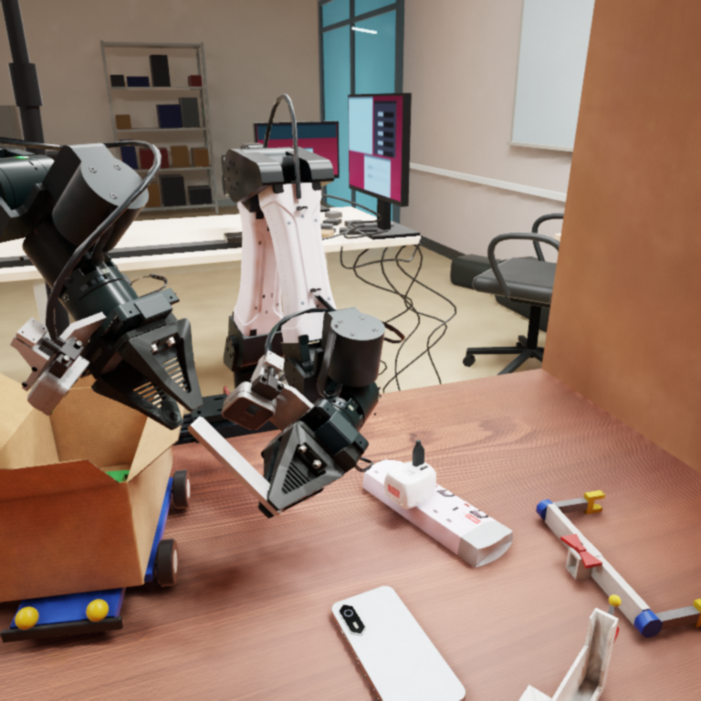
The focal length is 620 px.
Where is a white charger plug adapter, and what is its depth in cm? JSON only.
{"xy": [421, 484], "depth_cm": 74.1}
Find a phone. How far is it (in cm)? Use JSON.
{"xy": [422, 674], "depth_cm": 54.9}
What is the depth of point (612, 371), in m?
1.001
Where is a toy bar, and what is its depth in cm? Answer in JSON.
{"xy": [596, 564], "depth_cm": 64.4}
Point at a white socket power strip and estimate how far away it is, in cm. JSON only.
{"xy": [477, 538], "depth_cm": 69.2}
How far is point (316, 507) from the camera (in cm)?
79.2
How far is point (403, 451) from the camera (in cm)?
91.5
